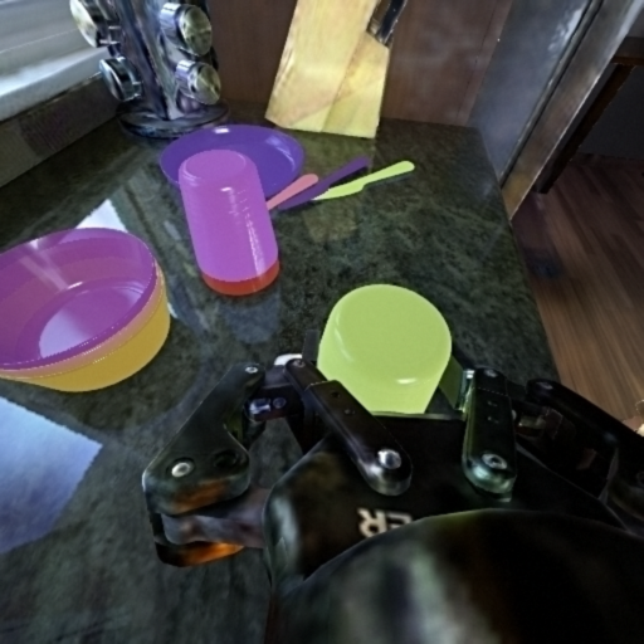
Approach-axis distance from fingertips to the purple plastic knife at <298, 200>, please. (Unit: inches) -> Depth-wise, along the approach, the purple plastic knife at <298, 200> lies in front of the fingers by 9.3 inches.
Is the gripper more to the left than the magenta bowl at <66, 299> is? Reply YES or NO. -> NO
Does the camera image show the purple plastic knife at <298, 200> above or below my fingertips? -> The purple plastic knife at <298, 200> appears above the fingertips in the camera image.
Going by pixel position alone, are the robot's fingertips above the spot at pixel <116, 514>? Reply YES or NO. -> YES.
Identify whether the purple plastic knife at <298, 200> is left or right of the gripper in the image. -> With respect to the fingers, the purple plastic knife at <298, 200> is located on the left.
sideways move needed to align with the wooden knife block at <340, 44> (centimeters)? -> The sideways correction needed to align the end effector with the wooden knife block at <340, 44> is 1.1 centimeters left.
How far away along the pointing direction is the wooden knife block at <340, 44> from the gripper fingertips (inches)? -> The wooden knife block at <340, 44> lies ahead of the gripper tips, along the gripper axis, by 13.6 inches.
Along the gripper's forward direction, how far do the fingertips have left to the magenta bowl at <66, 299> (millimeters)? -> Counting only the direction the gripper points, the magenta bowl at <66, 299> is ahead of the jaw tips by 73 millimeters.
